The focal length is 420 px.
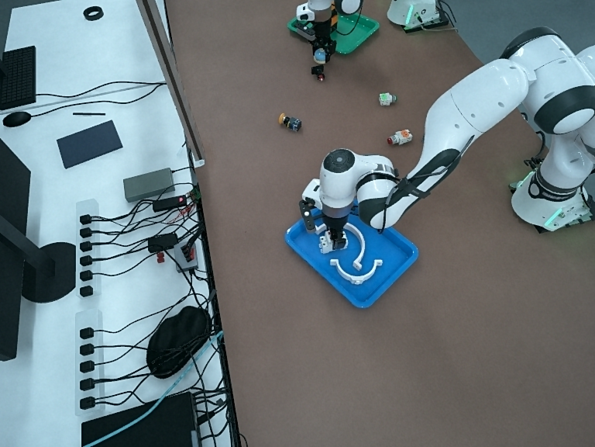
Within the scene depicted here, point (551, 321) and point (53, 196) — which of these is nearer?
point (551, 321)

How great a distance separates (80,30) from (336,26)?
1.167m

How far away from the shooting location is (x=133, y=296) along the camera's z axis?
1.215 meters

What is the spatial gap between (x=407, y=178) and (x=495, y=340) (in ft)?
1.829

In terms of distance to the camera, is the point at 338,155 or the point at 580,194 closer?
the point at 338,155

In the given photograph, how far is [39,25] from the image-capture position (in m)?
1.941

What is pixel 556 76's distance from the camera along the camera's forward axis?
73.8cm

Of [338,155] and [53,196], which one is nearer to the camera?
[338,155]

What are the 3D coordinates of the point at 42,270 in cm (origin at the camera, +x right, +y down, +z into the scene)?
(-73.5, 13.5, 120.4)

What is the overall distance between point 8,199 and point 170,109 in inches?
26.67

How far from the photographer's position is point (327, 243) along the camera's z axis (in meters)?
1.226

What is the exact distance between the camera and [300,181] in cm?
140.8

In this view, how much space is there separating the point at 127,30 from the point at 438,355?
1.859 m

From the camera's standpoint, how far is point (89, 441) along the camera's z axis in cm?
96.4

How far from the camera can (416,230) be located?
1292mm

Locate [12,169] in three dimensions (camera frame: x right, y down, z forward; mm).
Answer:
(-818, -154, 1195)

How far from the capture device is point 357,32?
1816mm

